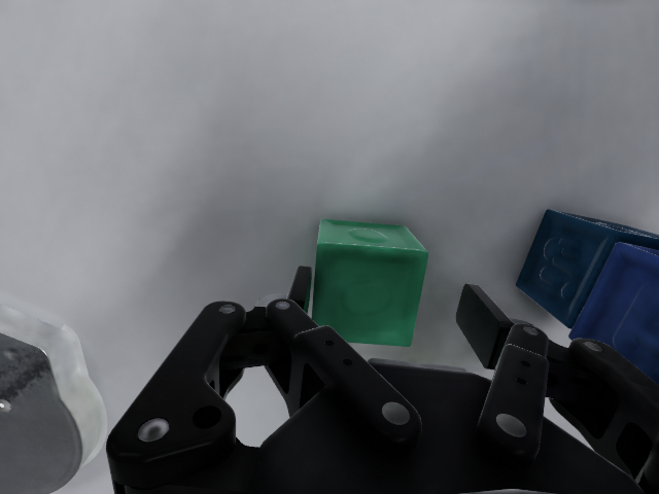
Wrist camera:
Measured in 3D, the distance from the spot at (168, 248) to the blue block at (561, 280) is 23.6cm.
Between the green block at (387, 294) and the spot at (527, 118), the distance is 13.0cm.
The camera sees the blue block at (561, 280) at a depth of 18.2cm.
Depth comparison of the green block at (387, 294) and the spot at (168, 248): the farther is the spot at (168, 248).
The spot at (613, 384) lies at roughly 9.9cm from the camera.
The camera is separated from the spot at (163, 25) by 17.1cm.
The segment joining the spot at (85, 443) and the spot at (613, 384) has a length of 32.1cm.
The depth of the spot at (85, 443) is 24.4cm.
